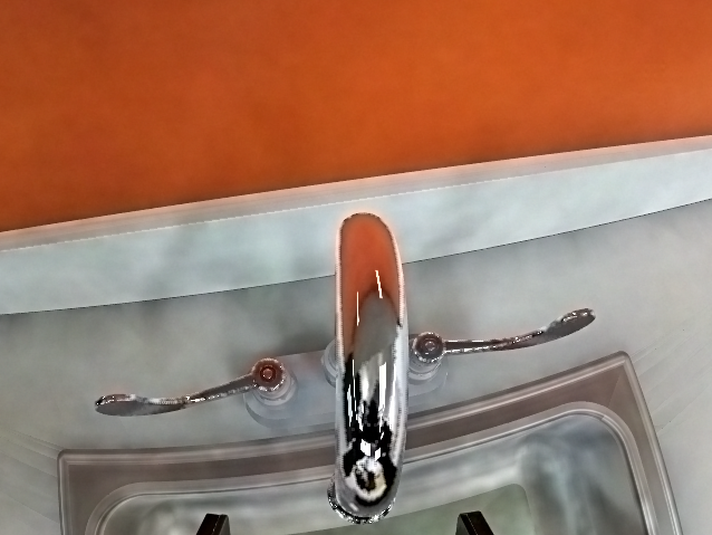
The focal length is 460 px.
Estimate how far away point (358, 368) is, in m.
0.102
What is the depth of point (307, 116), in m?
0.255
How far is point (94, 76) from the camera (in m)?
0.203
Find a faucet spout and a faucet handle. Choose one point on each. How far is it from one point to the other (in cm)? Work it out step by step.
Faucet spout: pixel (358, 378), depth: about 10.1 cm
Faucet handle: pixel (424, 352), depth: about 27.6 cm
Difference across the image: about 7.4 cm
Depth difference = 27.6 - 10.1 = 17.5 cm
Straight-line distance = sqrt(difference across the image^2 + depth difference^2) = sqrt(7.4^2 + 17.5^2) = 19.0 cm
